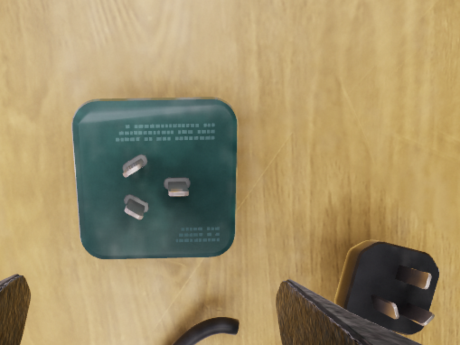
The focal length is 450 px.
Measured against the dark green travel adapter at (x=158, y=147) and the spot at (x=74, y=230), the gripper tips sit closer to the dark green travel adapter at (x=158, y=147).
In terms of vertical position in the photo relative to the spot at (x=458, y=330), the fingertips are further up.
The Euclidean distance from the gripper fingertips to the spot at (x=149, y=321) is 97 millimetres.
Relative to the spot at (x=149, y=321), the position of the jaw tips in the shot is higher.
